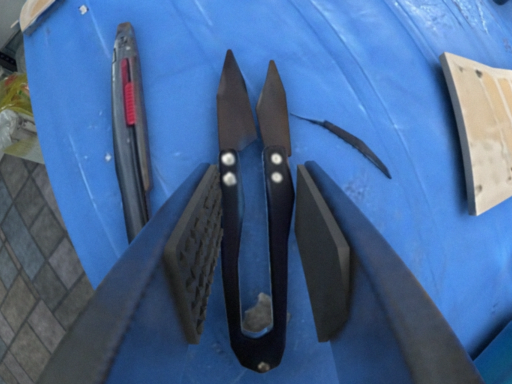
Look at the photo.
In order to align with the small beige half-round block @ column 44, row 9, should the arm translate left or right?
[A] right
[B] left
B
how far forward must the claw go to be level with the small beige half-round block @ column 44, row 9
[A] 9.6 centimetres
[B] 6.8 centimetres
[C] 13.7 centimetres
B
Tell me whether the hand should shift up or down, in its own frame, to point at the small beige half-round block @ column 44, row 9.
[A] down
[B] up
B
